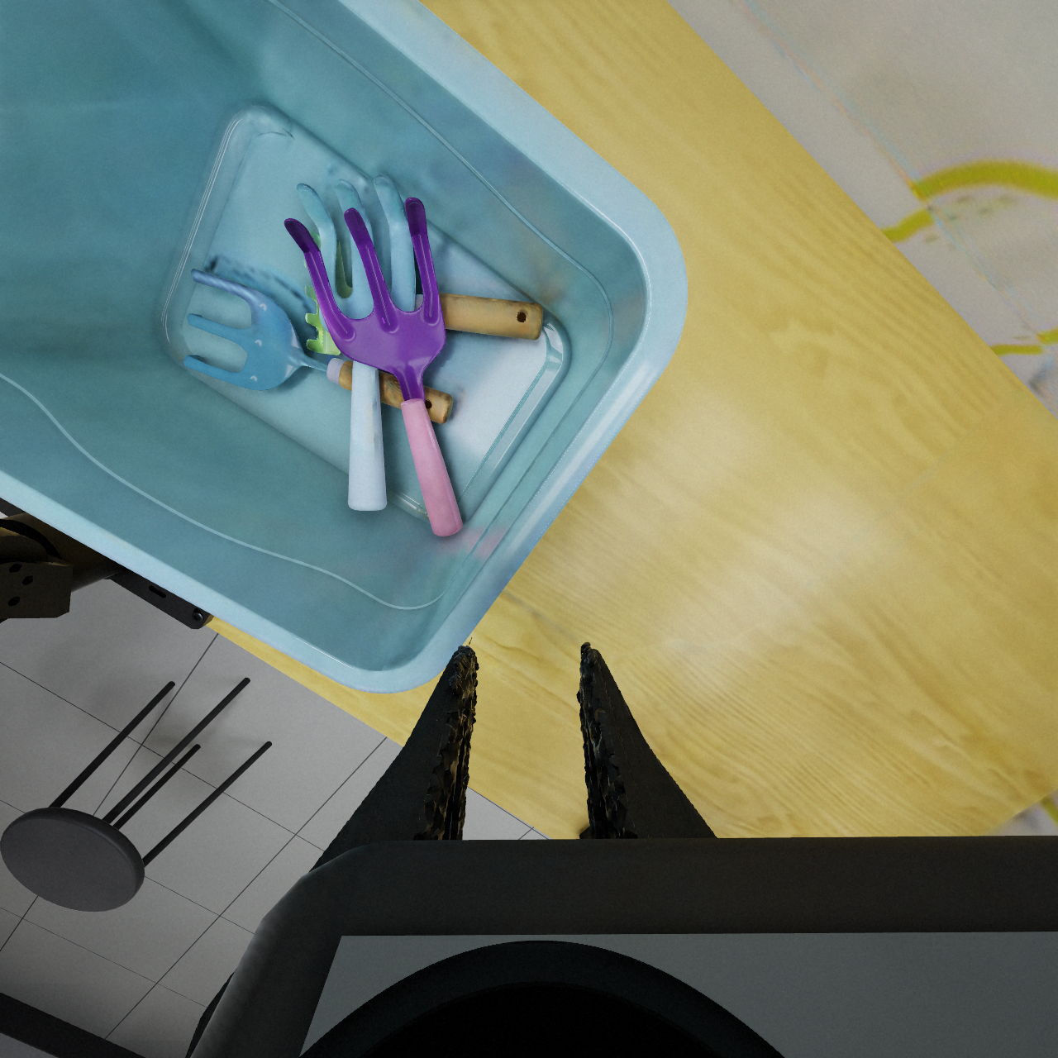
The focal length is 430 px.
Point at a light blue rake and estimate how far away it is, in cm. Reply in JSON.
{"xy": [371, 445], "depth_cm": 28.9}
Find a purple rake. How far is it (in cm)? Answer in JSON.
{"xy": [395, 339], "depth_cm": 28.2}
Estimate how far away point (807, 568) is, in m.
0.36
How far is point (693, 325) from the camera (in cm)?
30.9
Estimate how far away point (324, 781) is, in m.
1.45
